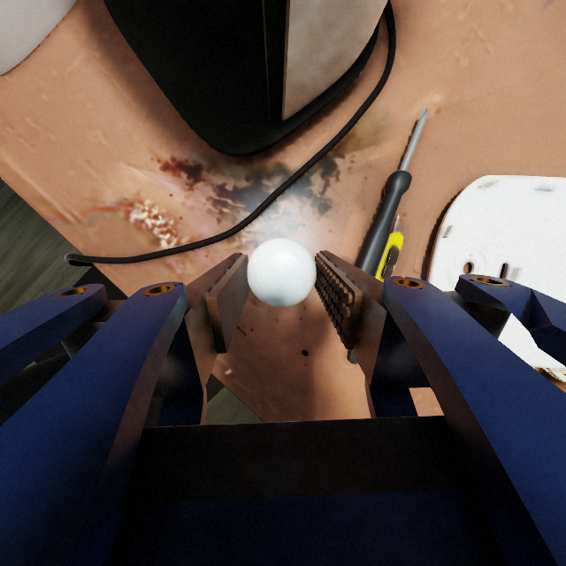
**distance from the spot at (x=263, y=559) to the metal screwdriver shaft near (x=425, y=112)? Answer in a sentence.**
It comes to 26.2 cm.

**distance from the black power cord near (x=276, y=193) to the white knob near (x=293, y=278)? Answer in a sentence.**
It comes to 11.7 cm.

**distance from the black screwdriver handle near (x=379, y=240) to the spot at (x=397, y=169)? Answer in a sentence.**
It comes to 7.9 cm.

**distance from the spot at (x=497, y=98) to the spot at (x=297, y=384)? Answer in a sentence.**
It comes to 35.0 cm.

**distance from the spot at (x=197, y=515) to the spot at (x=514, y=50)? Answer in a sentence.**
It comes to 36.1 cm.

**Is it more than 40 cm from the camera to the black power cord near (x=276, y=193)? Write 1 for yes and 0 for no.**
0

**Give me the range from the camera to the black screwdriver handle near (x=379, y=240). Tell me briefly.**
About 16.4 cm.

